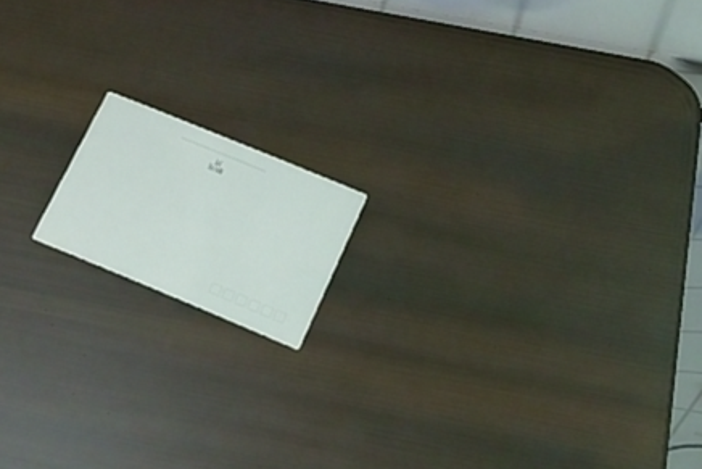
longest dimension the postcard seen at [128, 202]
143 mm.

